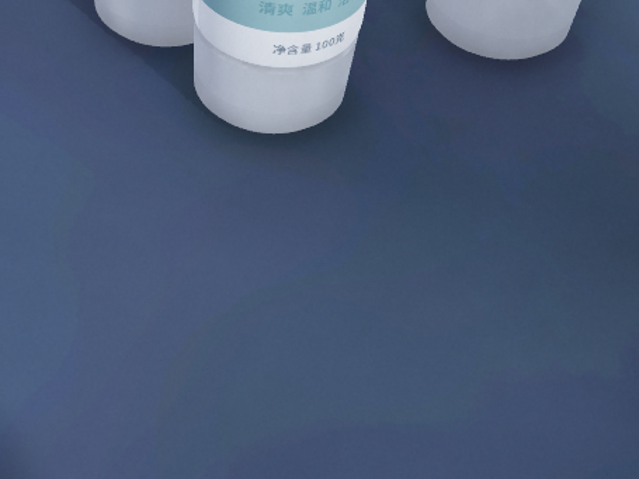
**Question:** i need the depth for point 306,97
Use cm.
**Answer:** about 27.0 cm

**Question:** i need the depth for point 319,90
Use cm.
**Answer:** about 27.1 cm

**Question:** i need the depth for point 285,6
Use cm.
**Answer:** about 24.9 cm

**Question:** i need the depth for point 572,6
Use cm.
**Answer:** about 29.9 cm

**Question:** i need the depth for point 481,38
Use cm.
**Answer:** about 30.0 cm

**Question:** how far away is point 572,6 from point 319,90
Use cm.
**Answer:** about 7.0 cm

